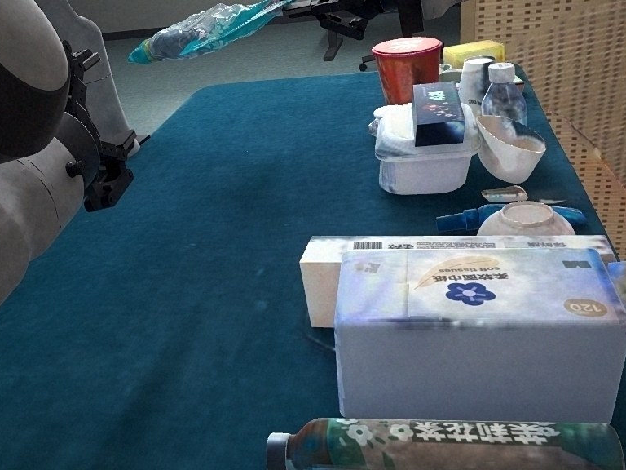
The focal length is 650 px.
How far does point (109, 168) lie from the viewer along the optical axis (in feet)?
1.950

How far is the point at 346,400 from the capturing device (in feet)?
1.650

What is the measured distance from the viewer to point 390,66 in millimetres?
1093

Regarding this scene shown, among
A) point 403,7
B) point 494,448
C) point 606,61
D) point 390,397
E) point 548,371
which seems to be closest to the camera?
point 494,448

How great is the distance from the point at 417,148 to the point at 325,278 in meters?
0.291

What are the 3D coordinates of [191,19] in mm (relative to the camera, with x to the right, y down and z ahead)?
(-162, -288, 861)

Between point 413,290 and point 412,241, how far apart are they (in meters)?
0.122

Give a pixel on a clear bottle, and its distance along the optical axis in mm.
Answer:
(509,102), 885 mm

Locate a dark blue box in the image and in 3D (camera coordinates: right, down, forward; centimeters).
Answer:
[433, 105], at (15.7, -16.9, 85.2)

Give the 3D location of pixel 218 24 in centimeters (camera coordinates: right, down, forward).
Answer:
(-11.7, -26.0, 79.8)

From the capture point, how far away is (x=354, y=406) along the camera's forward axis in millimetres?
505

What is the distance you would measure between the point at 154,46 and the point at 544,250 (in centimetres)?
58.5

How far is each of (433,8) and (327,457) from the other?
510mm

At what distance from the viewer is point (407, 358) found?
472 millimetres

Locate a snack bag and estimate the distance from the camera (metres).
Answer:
[199,36], 0.796 metres

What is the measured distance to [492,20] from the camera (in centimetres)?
148.3

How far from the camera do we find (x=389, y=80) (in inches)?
43.79

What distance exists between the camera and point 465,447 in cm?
41.8

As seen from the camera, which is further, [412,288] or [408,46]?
[408,46]

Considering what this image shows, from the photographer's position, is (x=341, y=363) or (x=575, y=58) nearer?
(x=341, y=363)
